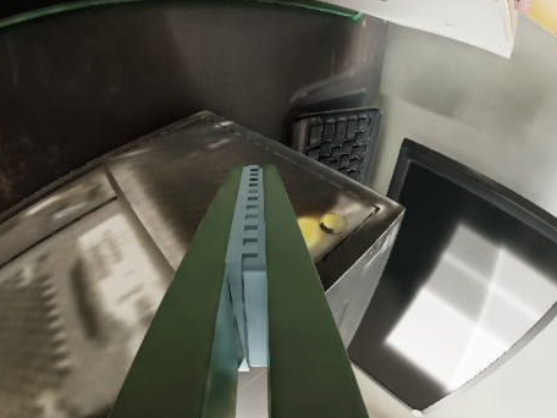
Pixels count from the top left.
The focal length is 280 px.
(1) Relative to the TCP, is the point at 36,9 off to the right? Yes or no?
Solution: No.
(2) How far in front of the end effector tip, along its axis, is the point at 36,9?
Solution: ~5.8 cm.
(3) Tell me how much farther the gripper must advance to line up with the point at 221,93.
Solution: ~16.5 cm.
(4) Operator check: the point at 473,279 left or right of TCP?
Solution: Right.
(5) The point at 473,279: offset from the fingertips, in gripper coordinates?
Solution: 28.0 cm right, 17.4 cm down, 15.0 cm forward.
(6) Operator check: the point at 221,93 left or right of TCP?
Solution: Left.
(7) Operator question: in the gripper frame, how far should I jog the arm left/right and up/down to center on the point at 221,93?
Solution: 3.0 cm left, 3.1 cm up.
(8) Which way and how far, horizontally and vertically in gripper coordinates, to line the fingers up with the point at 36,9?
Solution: 12.8 cm left, 9.6 cm up.
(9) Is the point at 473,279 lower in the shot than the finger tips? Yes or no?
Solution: Yes.
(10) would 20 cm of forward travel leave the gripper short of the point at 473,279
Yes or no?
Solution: No.
